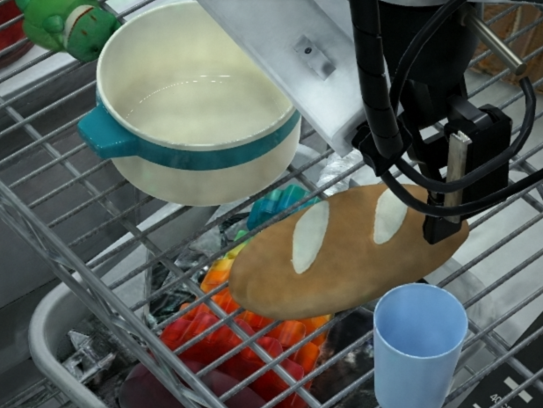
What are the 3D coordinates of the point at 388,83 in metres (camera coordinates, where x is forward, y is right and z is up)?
(0.752, 0.052, 0.053)

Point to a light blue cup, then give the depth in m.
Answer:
(421, 321), 0.917 m

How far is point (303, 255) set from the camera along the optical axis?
36.63 inches

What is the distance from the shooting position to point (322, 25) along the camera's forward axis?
2.524ft

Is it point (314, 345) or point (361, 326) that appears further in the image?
point (361, 326)

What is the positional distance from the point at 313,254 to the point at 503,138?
0.467 ft

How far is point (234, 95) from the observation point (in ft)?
3.538

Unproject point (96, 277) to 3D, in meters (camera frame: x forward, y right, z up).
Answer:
(0.977, -0.100, -0.042)

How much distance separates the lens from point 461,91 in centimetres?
84.9

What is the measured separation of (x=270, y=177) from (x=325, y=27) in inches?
10.07

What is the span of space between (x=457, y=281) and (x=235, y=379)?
0.297 m

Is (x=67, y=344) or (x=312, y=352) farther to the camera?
(x=67, y=344)

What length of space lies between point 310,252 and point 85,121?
159 millimetres

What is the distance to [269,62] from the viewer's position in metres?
0.773

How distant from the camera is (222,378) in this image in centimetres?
136.0

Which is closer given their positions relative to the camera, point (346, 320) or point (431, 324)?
point (431, 324)

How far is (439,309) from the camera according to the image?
90.6cm

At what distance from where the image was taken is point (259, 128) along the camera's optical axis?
1059 mm
